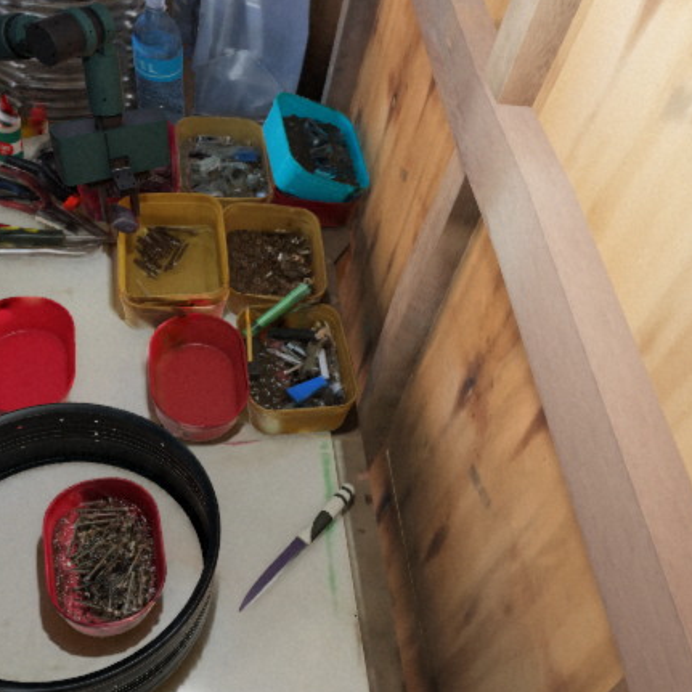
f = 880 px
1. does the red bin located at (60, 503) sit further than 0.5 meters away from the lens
yep
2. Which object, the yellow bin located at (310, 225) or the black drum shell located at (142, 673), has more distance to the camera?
the yellow bin
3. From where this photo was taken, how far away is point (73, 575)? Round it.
1.1 meters
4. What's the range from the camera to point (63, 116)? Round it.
1.6 meters
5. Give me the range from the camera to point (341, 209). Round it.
1.5 meters
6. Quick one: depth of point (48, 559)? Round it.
1.1 meters
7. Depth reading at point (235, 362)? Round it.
1.3 meters
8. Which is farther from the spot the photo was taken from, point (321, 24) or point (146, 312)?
point (321, 24)
